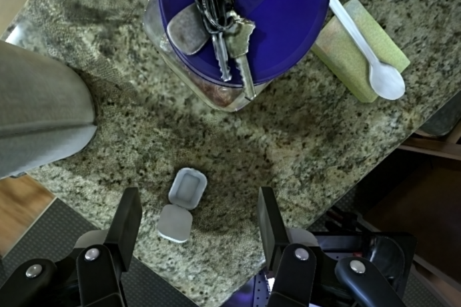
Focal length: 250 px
The axial distance from the jaws to the keys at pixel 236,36 is 72 mm.
In this image, the yellow rectangular block at pixel 334,36 sits on the gripper's right.
The gap from the gripper tips to the small white rounded block at pixel 183,183 is around 226 mm.
Depth-wise, along the approach, the yellow rectangular block at pixel 334,36 lies in front of the fingers by 240 mm.
In the left-right direction, the keys are displaced from the claw by 23 mm to the right.
The distance from the fingertips to the spot at 77,175 is 284 mm.
I need to move sideways to line up with the spot at 38,123, and the move is 146 mm to the left.
